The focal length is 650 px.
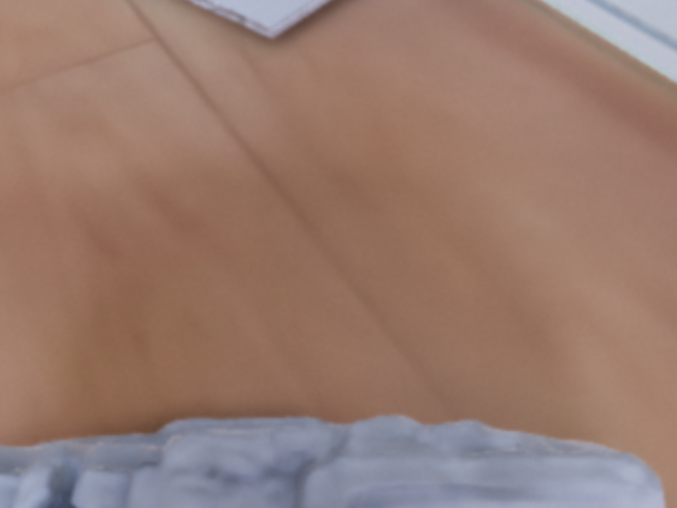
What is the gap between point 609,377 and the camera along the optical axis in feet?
0.798

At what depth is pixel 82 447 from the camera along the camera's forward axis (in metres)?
0.164

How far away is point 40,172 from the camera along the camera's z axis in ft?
1.057

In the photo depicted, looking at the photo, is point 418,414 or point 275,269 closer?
point 418,414

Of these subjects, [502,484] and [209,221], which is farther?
[209,221]

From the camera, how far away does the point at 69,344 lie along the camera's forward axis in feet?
0.845

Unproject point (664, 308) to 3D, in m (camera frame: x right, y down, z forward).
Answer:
(0.129, 0.022, 0.262)

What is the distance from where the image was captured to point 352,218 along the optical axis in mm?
297

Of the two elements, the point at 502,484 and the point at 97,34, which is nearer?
the point at 502,484

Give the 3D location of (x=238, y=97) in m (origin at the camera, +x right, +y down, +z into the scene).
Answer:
(-0.055, -0.085, 0.357)

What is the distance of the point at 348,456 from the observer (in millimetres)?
143

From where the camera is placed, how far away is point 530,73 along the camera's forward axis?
0.363 m

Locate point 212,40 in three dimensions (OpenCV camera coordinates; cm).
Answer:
(-7.7, -12.9, 39.3)

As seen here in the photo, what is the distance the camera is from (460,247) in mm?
285

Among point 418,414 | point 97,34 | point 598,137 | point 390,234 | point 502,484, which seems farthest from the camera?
point 97,34

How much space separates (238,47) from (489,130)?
15.9cm

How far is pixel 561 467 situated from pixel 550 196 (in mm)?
185

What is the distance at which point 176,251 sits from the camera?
0.287m

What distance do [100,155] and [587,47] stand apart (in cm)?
27.7

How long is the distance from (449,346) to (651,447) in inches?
3.00

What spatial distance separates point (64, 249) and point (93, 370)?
0.067m

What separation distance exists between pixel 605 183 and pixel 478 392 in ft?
0.425

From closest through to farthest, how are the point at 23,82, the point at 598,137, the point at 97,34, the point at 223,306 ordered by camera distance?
the point at 223,306
the point at 598,137
the point at 23,82
the point at 97,34
